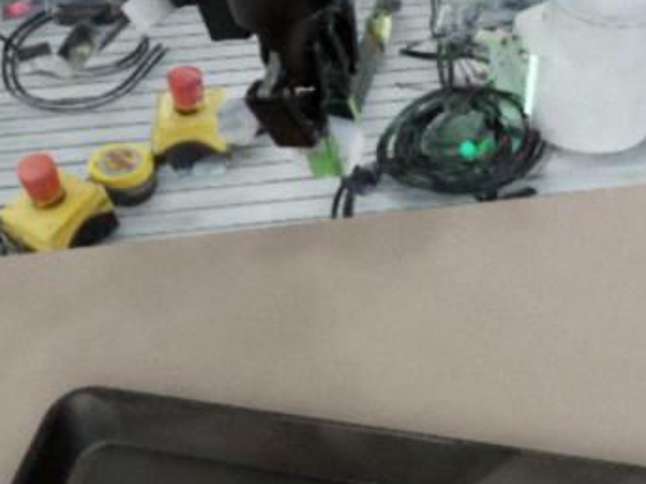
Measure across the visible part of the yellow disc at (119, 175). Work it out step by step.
Real span ≈ 6.6 cm
Endpoints: (88, 175), (156, 175)
Apparent span = 156 - 88 = 68 px
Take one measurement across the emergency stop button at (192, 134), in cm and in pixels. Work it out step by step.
Real span ≈ 11.5 cm
Endpoints: (186, 66), (196, 175)
Apparent span = √((196 - 186)² + (175 - 66)²) = 109 px
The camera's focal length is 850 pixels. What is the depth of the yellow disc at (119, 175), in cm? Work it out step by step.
Depth = focal length × real span / apparent span = 850 × 6.6 / 68 = 82.5 cm
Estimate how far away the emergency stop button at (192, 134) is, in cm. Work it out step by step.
Depth = focal length × real span / apparent span = 850 × 11.5 / 109 = 89.7 cm
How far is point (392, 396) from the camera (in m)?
0.532
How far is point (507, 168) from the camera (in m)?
0.853
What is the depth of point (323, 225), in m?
0.650
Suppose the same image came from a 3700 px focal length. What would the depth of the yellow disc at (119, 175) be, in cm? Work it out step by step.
Depth = focal length × real span / apparent span = 3700 × 6.6 / 68 = 359.1 cm
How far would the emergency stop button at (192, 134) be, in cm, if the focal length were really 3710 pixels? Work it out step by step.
Depth = focal length × real span / apparent span = 3710 × 11.5 / 109 = 391.4 cm
